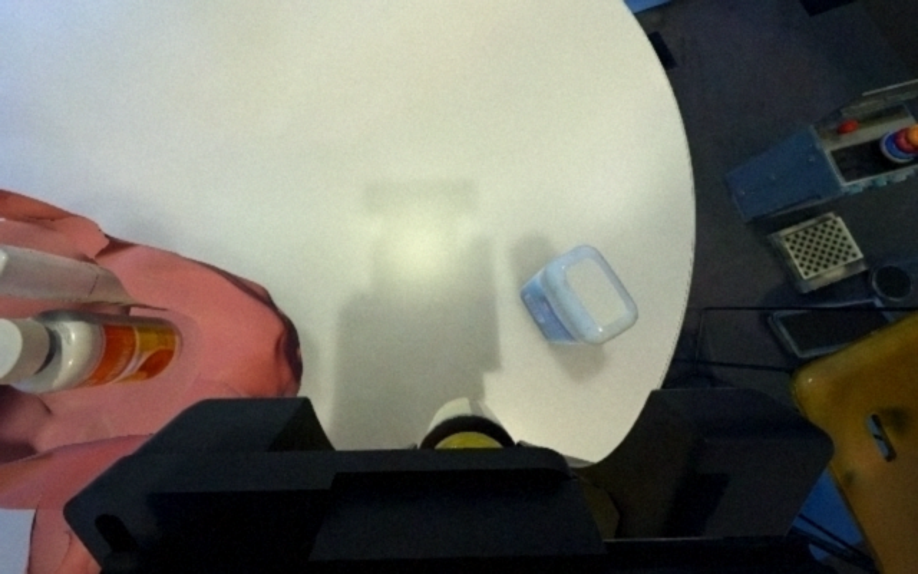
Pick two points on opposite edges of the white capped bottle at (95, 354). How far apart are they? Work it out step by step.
Real size ~ 5.4 cm
Edges: (90, 311), (99, 385)
Size in the image = sqrt((99 - 90)**2 + (385 - 311)**2) = 75 px
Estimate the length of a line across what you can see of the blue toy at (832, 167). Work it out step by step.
Real size ~ 29.2 cm
Edges: (819, 119), (840, 196)
Size in the image = sqrt((840 - 819)**2 + (196 - 119)**2) = 80 px
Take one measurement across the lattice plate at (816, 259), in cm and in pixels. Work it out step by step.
Real size ~ 20.7 cm
Edges: (813, 225), (830, 269)
Size in the image = sqrt((830 - 813)**2 + (269 - 225)**2) = 47 px
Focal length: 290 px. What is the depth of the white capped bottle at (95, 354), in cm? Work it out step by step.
Distance = focal length * real size / size in the image = 290 * 5.4 / 75 = 20.9 cm
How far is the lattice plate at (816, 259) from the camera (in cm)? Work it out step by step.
Distance = focal length * real size / size in the image = 290 * 20.7 / 47 = 127.7 cm
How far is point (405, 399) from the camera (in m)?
0.259
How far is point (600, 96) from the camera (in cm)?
31.4
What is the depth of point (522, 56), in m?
0.325
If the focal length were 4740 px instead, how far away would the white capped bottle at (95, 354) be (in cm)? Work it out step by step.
Distance = focal length * real size / size in the image = 4740 * 5.4 / 75 = 341.3 cm
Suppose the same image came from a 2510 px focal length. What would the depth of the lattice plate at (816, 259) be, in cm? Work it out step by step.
Distance = focal length * real size / size in the image = 2510 * 20.7 / 47 = 1105.5 cm
